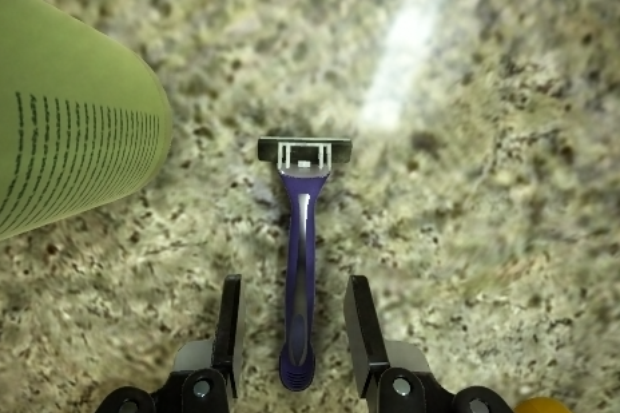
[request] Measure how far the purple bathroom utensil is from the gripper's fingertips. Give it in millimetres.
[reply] 7 mm
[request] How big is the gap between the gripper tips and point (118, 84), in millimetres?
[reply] 93 mm
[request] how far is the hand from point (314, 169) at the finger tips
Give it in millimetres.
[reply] 48 mm
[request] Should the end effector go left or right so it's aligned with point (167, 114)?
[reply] left
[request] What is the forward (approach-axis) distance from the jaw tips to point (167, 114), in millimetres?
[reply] 44 mm
